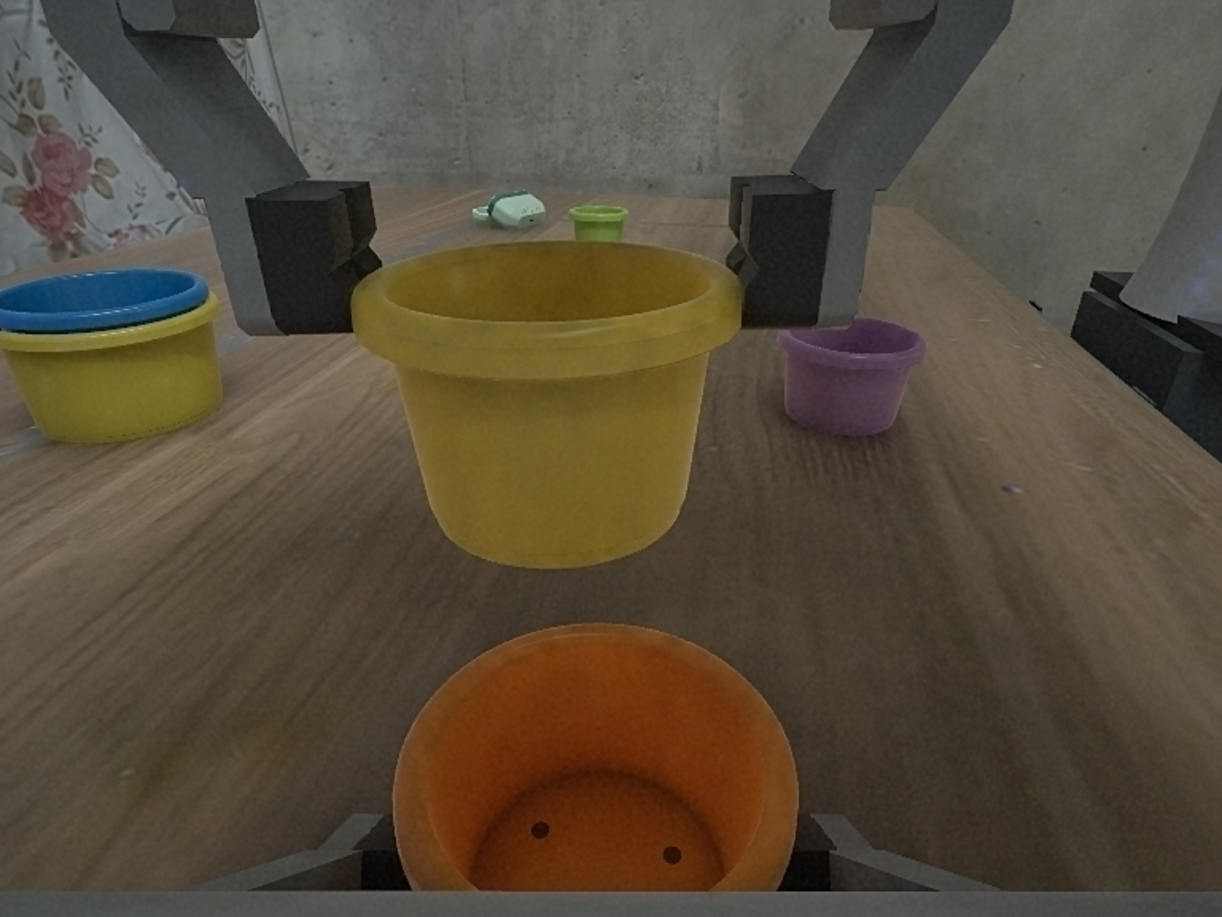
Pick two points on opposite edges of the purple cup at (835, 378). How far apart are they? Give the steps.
Actual size ≈ 5.0 cm
Edge pixels: (784, 385), (909, 370)
Size in the image = √((909 − 784)² + (385 − 370)²) = 126 px
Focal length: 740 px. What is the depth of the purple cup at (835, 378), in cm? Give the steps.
Depth = focal length × actual size / size in the image = 740 × 5.0 / 126 = 29.4 cm
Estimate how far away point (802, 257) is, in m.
0.090
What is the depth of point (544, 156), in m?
0.973
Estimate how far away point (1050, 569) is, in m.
0.221
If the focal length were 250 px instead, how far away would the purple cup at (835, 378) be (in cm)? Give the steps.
Depth = focal length × actual size / size in the image = 250 × 5.0 / 126 = 9.9 cm
